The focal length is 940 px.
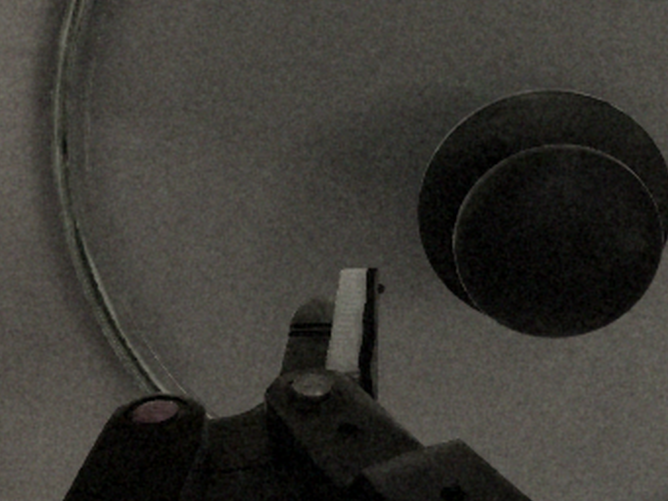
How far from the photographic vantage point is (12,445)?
0.954ft

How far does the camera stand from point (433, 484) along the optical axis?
0.092 meters

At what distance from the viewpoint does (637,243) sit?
19.2 centimetres

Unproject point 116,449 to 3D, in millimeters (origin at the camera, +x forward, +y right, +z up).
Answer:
(106, -24, -22)

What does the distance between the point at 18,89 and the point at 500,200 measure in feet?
0.435

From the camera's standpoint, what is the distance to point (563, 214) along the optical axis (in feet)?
0.620

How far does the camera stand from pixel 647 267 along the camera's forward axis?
195mm

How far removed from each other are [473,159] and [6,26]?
124 mm

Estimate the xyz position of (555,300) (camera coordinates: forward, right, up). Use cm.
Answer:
(19.7, 4.7, -1.0)

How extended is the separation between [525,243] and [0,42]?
144 mm

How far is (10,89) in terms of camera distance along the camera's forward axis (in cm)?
24.6

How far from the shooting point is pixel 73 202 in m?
0.247

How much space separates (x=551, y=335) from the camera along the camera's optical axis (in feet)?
0.671

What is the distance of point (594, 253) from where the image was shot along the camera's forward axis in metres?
0.191

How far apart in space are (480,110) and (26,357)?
0.506 feet

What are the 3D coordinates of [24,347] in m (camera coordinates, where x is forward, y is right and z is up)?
(0.277, -0.090, -0.028)
